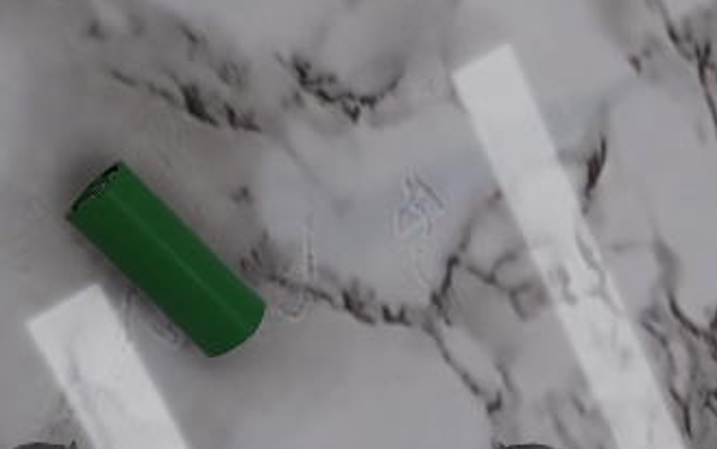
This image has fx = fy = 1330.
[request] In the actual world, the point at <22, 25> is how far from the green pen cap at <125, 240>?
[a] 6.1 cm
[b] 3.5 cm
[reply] [b] 3.5 cm
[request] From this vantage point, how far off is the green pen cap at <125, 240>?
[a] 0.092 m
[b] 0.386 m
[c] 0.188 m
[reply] [c] 0.188 m
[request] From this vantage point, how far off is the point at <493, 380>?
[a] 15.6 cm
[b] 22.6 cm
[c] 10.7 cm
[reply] [b] 22.6 cm
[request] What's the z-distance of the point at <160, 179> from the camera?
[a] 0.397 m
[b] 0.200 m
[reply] [b] 0.200 m
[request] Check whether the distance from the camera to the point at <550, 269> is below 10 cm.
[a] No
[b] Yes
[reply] [a] No
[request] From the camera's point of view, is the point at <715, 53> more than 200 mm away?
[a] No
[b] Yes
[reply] [b] Yes
